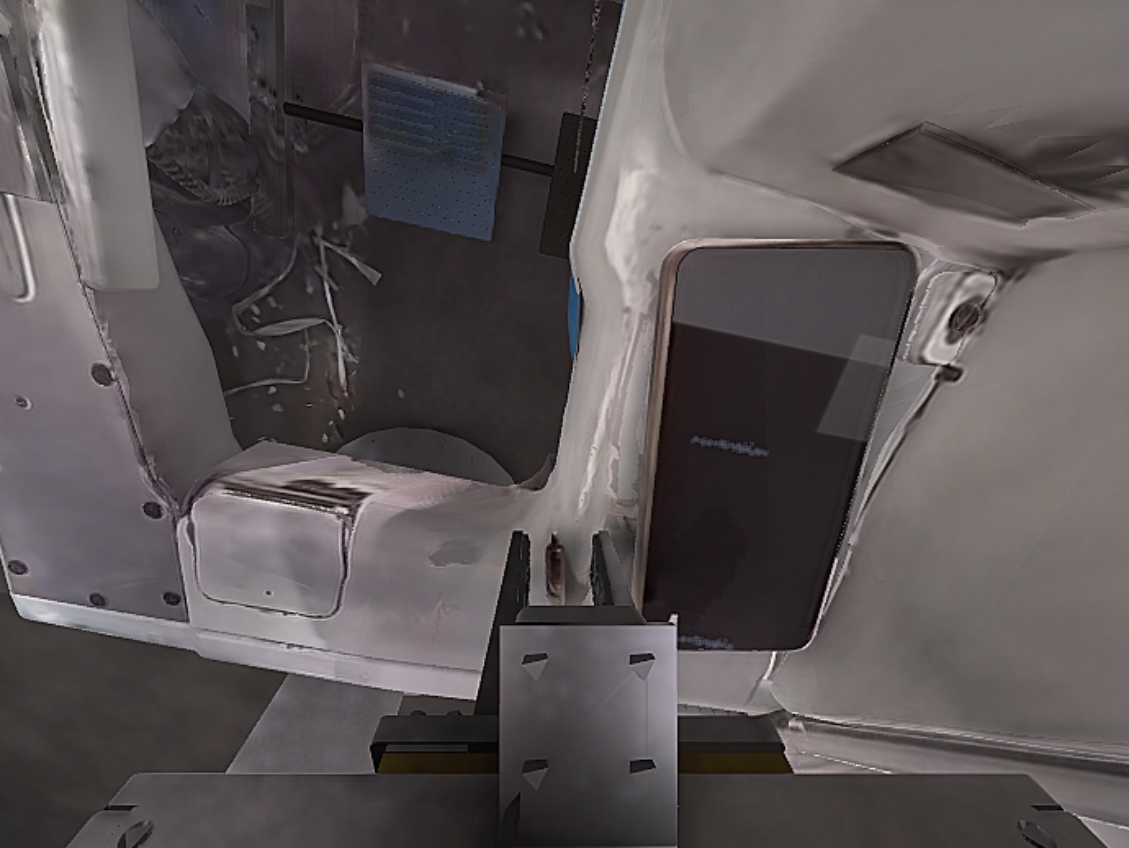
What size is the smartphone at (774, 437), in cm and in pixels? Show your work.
Real size: about 16.3 cm
Edges: (755, 651), (792, 239)
Size in the image = sqrt((792 - 755)^2 + (651 - 239)^2) = 414 px
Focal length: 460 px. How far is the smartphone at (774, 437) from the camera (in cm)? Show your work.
Depth = focal length * real size / size in the image = 460 * 16.3 / 414 = 18.1 cm
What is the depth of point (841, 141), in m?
0.109
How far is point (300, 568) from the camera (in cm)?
21.4
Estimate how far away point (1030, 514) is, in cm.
12.5
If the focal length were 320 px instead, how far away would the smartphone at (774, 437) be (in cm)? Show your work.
Depth = focal length * real size / size in the image = 320 * 16.3 / 414 = 12.6 cm
